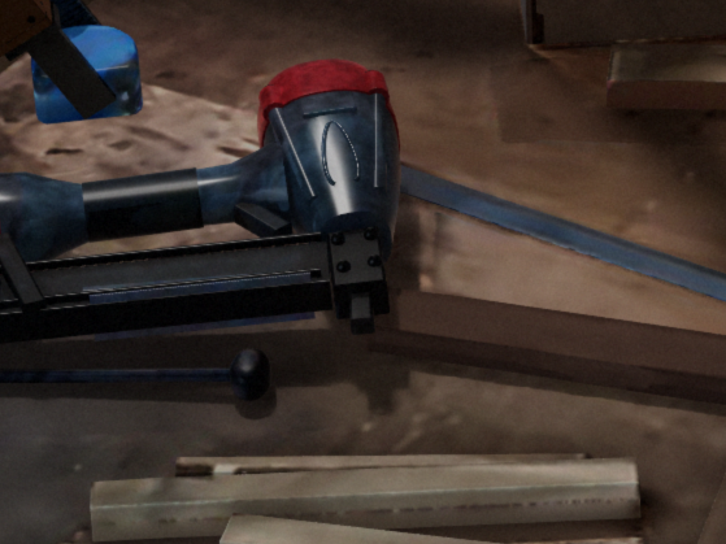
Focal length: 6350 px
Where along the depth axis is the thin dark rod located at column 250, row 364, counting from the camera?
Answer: About 3.98 meters.
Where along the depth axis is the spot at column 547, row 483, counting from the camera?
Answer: About 3.86 meters.
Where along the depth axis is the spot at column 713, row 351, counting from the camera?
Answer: About 3.98 meters.
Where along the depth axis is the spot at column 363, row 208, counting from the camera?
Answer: About 4.05 meters.
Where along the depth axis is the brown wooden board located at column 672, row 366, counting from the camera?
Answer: About 3.97 meters.
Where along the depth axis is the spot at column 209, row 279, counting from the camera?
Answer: About 4.01 meters.
